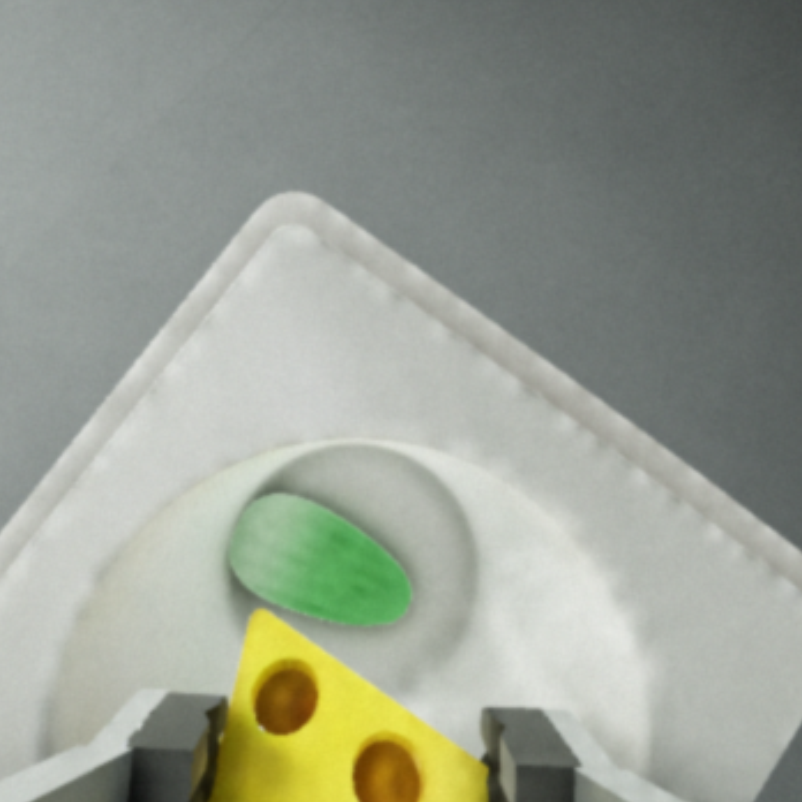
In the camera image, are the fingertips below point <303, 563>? Yes
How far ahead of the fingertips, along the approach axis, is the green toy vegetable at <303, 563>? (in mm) 85 mm
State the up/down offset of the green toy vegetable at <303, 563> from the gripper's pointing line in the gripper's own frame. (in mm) Up 9 mm
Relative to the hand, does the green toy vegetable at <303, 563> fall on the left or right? Left
